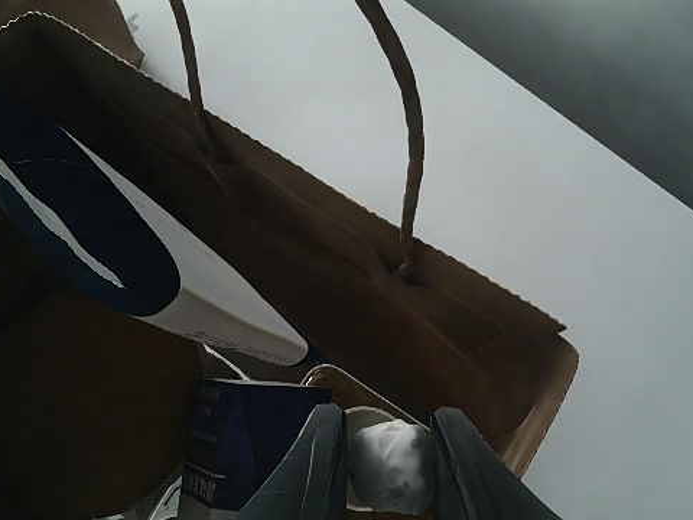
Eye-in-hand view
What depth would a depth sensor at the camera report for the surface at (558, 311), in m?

0.409 meters

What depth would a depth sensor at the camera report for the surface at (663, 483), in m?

0.373 meters

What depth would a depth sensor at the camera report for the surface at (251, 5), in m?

0.493 meters

